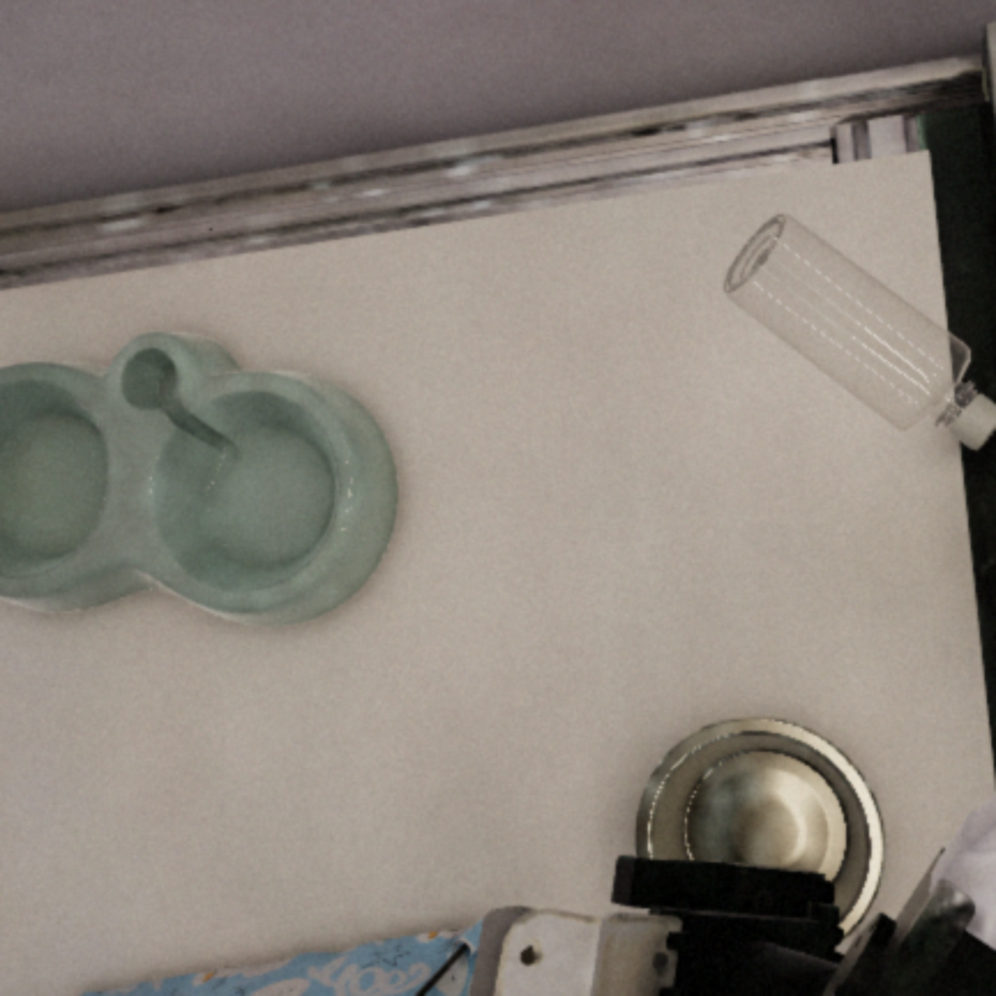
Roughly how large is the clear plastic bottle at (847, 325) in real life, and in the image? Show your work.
Actual size ≈ 14.8 cm
Edges: (742, 247), (963, 410)
Size in the image = √((963 - 742)² + (410 - 247)²) = 275 px
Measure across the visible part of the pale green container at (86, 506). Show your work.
Actual size ≈ 16.0 cm
Edges: (153, 590), (170, 332)
Size in the image = √((170 - 153)² + (590 - 332)²) = 259 px
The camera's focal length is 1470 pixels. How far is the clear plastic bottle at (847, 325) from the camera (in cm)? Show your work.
Distance from the camera = focal length × actual size / size in the image = 1470 × 14.8 / 275 = 79.1 cm
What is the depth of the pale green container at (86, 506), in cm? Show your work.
Distance from the camera = focal length × actual size / size in the image = 1470 × 16.0 / 259 = 90.8 cm
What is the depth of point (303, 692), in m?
0.908
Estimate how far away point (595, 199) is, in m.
0.910
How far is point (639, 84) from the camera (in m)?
0.894
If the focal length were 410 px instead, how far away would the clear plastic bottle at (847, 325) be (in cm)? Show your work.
Distance from the camera = focal length × actual size / size in the image = 410 × 14.8 / 275 = 22.1 cm
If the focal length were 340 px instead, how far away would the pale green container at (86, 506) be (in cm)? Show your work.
Distance from the camera = focal length × actual size / size in the image = 340 × 16.0 / 259 = 21.0 cm
